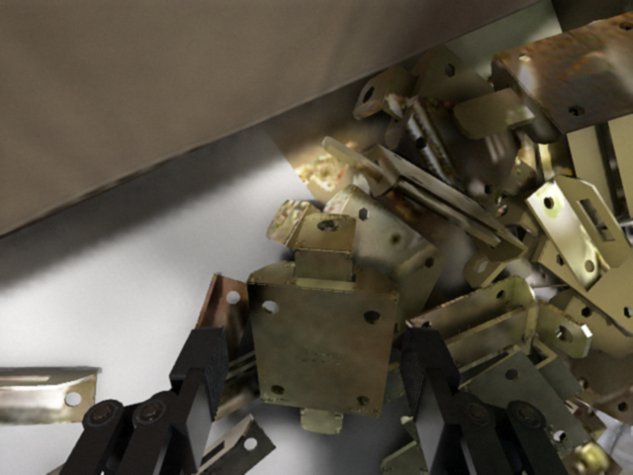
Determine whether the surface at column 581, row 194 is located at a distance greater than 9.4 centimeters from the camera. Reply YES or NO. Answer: YES
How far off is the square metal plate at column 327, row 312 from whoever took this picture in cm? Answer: 9.4
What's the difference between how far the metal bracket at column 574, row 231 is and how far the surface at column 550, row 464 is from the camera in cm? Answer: 6.2
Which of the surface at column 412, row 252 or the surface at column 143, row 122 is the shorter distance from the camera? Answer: surface at column 143, row 122
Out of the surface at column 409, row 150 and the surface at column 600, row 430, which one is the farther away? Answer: surface at column 600, row 430
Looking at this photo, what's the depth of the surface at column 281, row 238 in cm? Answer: 11.2
